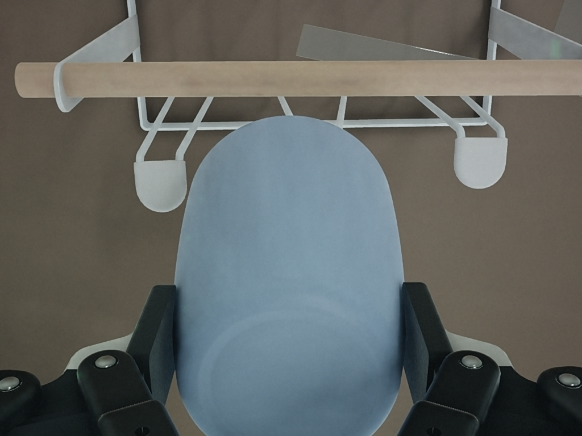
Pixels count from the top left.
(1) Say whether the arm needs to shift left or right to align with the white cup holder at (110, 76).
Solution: Left for the white cup holder at (110, 76).
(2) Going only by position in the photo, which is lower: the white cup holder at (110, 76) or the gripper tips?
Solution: In the photo, the gripper tips appear lower than the white cup holder at (110, 76).
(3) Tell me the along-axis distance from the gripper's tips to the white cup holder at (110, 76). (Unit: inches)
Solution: The white cup holder at (110, 76): 3.9 in.
